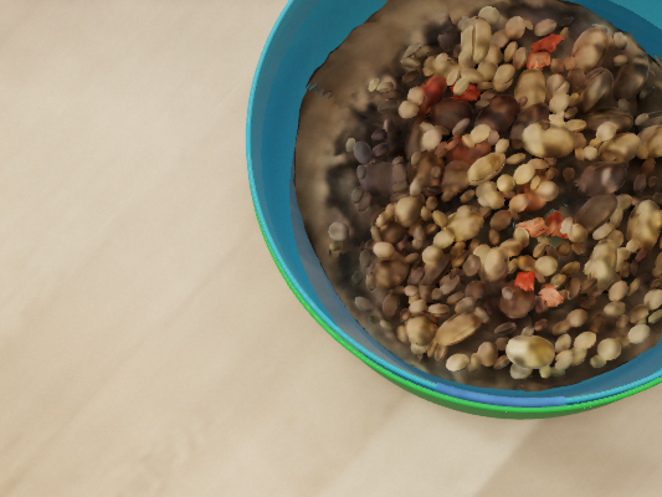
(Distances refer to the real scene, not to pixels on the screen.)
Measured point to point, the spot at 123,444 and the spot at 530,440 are 3.6 in apart.
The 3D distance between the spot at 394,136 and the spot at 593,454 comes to 3.3 in.
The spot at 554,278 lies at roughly 22.1 in from the camera.
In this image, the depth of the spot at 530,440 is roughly 22.7 in.
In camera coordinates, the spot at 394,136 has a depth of 22.6 in.
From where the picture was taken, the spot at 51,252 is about 23.4 in away.
